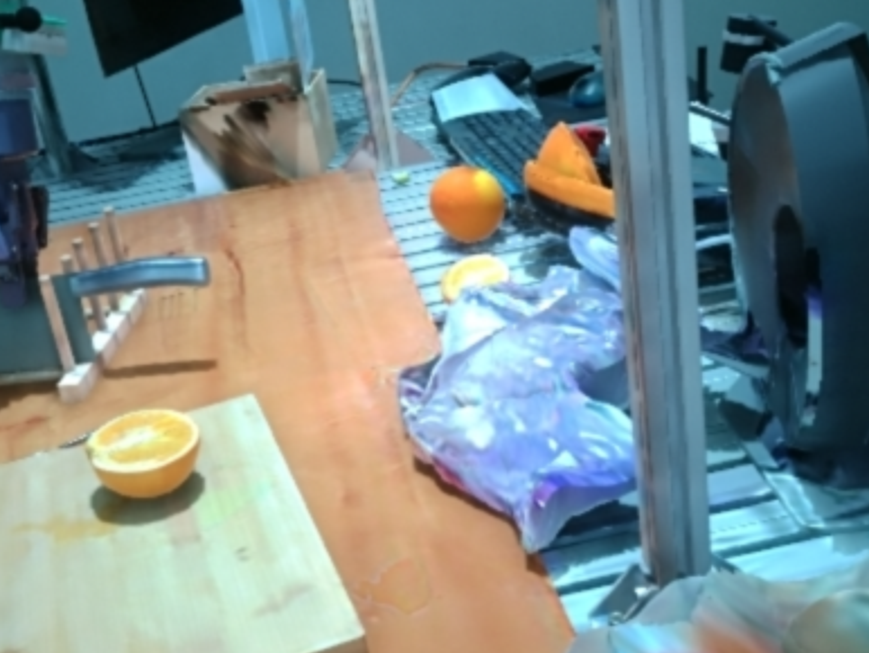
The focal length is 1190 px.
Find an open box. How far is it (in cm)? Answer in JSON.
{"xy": [253, 131], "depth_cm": 149.2}
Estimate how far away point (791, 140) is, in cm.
66.0
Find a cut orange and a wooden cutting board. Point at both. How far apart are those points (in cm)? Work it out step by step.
Cut orange: at (133, 422), depth ≈ 85.1 cm
Wooden cutting board: at (136, 588), depth ≈ 73.8 cm
Offset in the image plane ≈ 9.9 cm
Depth offset = 85.1 − 73.8 = 11.3 cm
Total distance = √(offset in the image plane² + depth offset²) = √(9.9² + 11.3²) = 15.0 cm
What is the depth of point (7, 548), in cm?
80.3
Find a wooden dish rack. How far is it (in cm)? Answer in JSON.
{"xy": [104, 345], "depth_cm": 108.2}
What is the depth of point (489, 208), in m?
1.196
